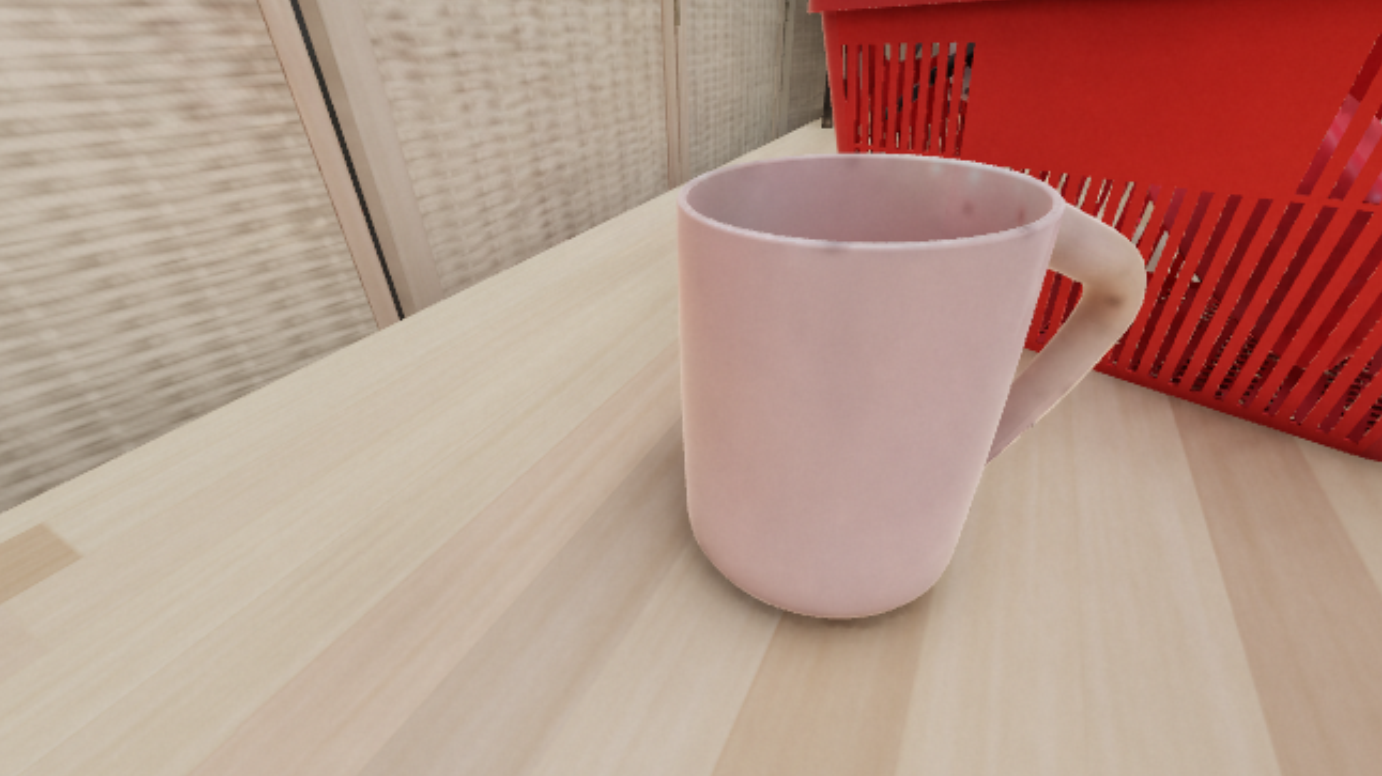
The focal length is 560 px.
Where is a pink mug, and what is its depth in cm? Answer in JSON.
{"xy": [820, 366], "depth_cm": 10.4}
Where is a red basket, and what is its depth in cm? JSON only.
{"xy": [1194, 116], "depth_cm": 17.5}
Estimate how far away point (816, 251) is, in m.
0.093
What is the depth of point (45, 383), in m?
0.256
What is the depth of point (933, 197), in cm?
14.6
